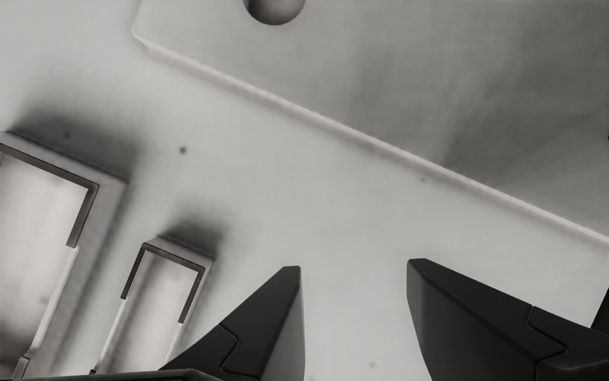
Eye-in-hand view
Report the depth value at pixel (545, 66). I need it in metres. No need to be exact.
Roughly 0.12 m.
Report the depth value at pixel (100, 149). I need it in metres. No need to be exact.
Roughly 0.14 m.
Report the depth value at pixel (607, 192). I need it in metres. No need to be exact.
Roughly 0.13 m.
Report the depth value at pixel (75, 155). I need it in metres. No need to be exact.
Roughly 0.14 m.
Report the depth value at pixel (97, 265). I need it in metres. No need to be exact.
Roughly 0.14 m.
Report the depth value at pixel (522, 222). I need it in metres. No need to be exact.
Roughly 0.14 m.
